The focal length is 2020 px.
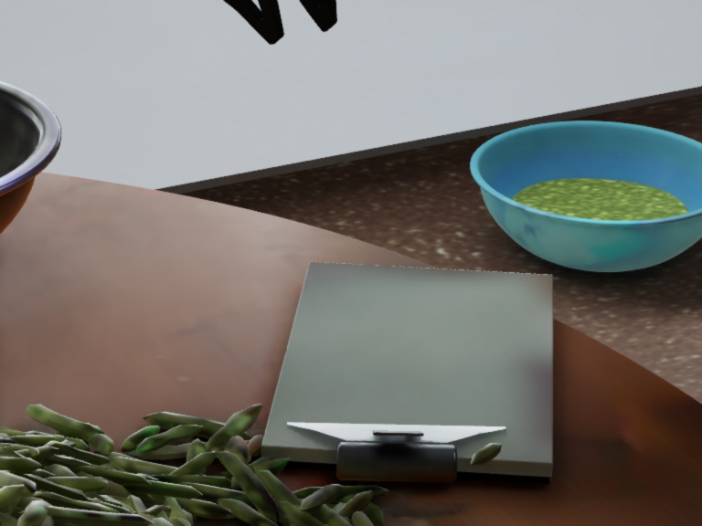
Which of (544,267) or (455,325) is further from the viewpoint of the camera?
(544,267)

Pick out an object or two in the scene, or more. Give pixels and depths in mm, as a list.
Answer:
- flat rectangular board (371, 378): 1048 mm

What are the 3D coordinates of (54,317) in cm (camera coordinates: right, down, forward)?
(-16.7, 3.1, 113.4)

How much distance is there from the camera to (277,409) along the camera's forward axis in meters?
1.017

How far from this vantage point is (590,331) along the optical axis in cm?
280.6

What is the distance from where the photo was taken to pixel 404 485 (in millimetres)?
978

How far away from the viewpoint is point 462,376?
1051mm

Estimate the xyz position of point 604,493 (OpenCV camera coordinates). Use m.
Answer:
(0.123, 0.112, 0.974)

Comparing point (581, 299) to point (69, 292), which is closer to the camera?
point (69, 292)

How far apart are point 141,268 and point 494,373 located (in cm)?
24.8

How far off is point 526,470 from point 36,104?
0.422 metres

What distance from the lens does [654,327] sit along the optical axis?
281.9 cm

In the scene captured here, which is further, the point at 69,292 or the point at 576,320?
the point at 576,320

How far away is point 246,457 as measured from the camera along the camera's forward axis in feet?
3.207

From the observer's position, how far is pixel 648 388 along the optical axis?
3.512 ft

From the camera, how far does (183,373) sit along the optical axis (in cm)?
107.7

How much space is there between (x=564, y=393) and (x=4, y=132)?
1.331ft

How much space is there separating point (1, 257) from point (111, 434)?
0.740 feet
